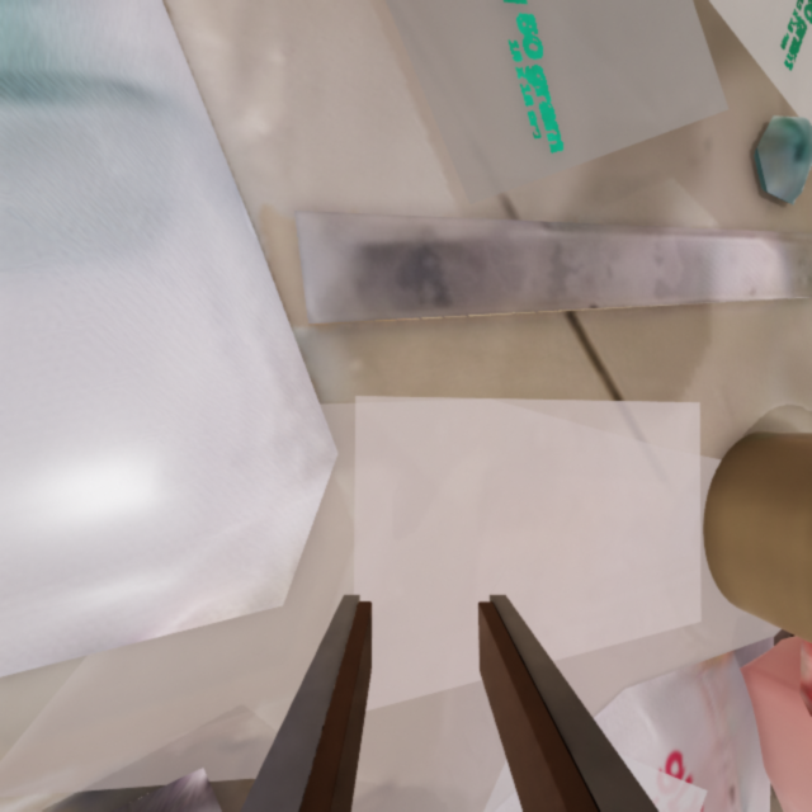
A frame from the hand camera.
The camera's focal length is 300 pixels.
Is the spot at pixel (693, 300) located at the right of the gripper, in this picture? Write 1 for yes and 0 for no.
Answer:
1
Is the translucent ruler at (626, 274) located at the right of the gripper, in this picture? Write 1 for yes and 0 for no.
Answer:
1
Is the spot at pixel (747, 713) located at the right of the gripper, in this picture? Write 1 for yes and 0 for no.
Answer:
1
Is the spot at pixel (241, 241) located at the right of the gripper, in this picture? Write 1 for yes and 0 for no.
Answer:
0
